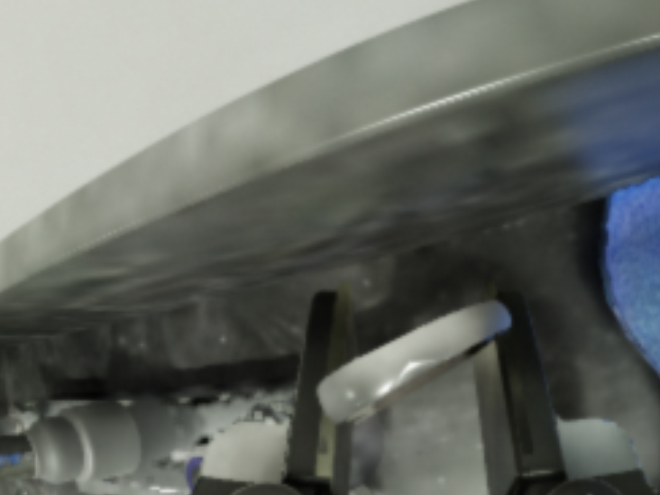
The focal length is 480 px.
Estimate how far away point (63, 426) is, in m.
0.153
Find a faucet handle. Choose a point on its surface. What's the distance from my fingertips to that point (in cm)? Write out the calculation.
Where the fingertips would meet: pixel (416, 326), depth ~ 9.1 cm
Faucet handle: pixel (396, 377), depth ~ 5.1 cm
Forward = object depth - fingertip depth = 5.1 - 9.1 = -4.0 cm
Right of the fingertips ~ -0.4 cm
Down from the fingertips ~ -0.3 cm
Total distance = sqrt(forward**2 + right**2 + down**2) = sqrt((-4.0)**2 + (-0.4)**2 + (-0.3)**2) = 4.0 cm
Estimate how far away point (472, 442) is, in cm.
15.2
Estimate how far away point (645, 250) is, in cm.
12.2
